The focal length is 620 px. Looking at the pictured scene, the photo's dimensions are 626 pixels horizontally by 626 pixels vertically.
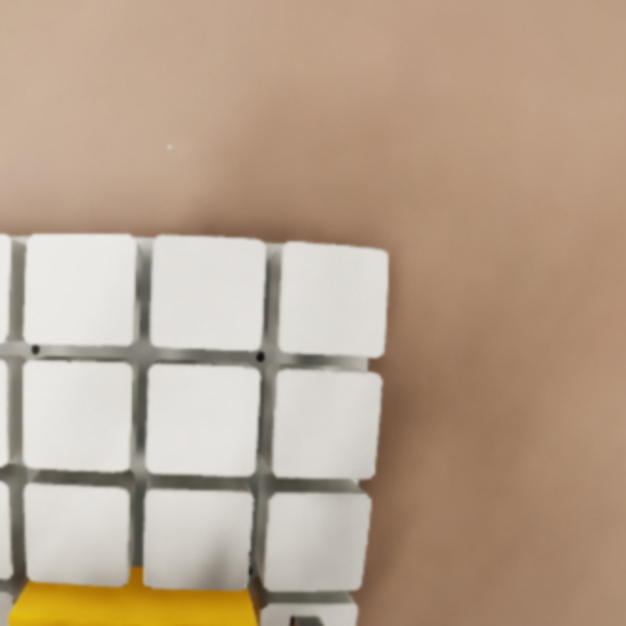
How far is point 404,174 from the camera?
7.45 inches

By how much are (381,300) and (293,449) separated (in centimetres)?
4.4

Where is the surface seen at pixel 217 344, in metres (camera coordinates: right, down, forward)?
(-0.023, 0.008, 0.151)

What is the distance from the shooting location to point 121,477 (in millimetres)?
155

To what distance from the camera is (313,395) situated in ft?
0.510

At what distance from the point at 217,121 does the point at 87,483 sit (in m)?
0.110

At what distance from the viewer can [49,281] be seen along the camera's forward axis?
5.61 inches

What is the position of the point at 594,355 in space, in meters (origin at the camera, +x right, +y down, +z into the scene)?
(0.099, 0.011, 0.203)

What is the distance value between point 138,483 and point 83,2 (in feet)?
0.490

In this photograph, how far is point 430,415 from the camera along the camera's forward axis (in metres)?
0.190

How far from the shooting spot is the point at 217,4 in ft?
0.586

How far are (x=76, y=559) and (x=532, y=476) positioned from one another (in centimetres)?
14.8

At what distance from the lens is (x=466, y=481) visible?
19.2cm

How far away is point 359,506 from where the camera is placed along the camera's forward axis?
0.518 ft

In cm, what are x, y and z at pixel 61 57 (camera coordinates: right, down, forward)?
(-7.2, -8.1, 16.8)

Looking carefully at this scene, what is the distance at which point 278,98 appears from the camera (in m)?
0.182
